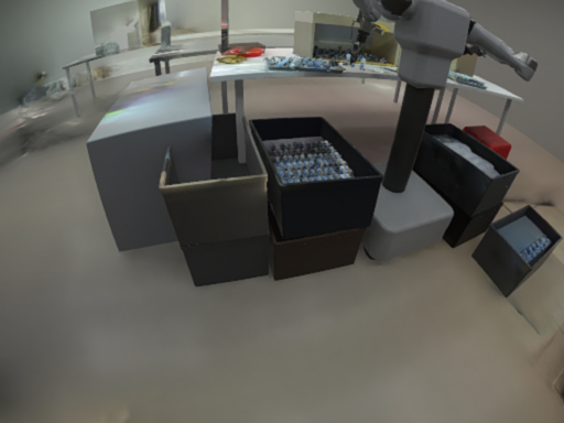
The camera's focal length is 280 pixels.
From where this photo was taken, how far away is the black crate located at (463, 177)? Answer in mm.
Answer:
About 1209 mm from the camera.
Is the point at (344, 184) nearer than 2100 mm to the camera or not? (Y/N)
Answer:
Y
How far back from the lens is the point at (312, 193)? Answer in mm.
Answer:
934 mm, roughly.
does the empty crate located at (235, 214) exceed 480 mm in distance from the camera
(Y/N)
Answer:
Y
